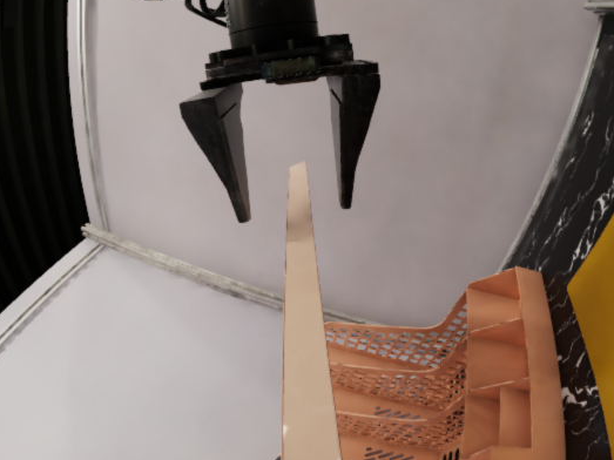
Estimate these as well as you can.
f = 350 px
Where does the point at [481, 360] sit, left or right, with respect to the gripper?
right
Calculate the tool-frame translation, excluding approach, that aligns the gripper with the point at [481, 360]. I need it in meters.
right: 0.202 and down: 0.165
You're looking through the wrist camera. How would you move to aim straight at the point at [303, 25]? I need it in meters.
left: 0.006 and up: 0.161
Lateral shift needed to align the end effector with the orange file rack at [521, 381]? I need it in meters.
right: 0.217
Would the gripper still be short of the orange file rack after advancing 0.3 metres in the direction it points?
No.
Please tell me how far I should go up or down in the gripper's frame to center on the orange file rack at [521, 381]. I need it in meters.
down: 0.145
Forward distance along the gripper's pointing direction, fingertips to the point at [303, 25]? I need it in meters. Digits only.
0.134
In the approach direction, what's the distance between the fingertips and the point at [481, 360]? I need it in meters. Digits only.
0.235
